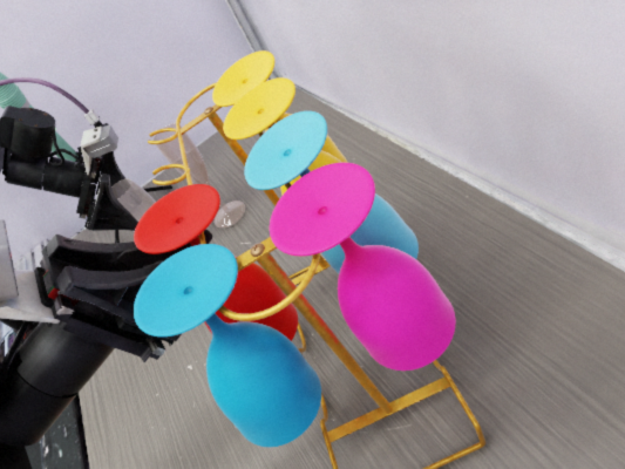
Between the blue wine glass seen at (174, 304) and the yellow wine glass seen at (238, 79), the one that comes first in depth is the blue wine glass.
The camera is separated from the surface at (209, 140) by 115.7cm.
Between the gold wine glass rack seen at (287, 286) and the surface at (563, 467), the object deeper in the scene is the surface at (563, 467).
